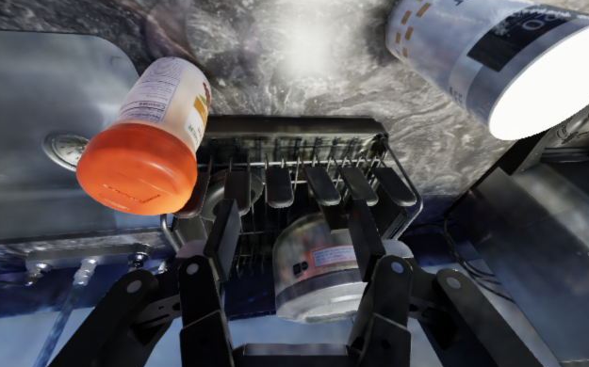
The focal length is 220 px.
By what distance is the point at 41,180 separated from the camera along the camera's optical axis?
52.1cm

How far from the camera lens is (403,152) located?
41.9cm

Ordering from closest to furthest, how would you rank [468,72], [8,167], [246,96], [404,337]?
[404,337] → [468,72] → [246,96] → [8,167]

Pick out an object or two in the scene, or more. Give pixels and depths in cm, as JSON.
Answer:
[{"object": "creamer bottle", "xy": [182, 112], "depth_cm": 19.2}, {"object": "faucet", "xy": [35, 261], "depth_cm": 47.2}]

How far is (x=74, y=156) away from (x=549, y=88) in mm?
772

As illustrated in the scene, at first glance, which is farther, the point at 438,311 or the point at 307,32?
the point at 307,32

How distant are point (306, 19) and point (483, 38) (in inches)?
6.59

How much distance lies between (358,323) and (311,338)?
533 mm

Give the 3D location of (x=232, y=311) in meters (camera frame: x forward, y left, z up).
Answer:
(0.455, 0.130, -0.268)

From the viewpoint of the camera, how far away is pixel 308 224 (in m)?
0.296

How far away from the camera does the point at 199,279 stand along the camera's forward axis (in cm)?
7.9

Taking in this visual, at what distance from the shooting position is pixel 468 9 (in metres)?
0.169

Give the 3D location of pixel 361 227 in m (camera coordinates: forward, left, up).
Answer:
(0.105, -0.032, -0.021)

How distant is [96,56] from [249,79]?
28.9cm

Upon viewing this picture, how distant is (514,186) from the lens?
447mm

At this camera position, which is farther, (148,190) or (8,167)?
(8,167)

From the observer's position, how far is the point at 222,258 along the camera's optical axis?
0.320 feet

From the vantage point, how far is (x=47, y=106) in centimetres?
40.4
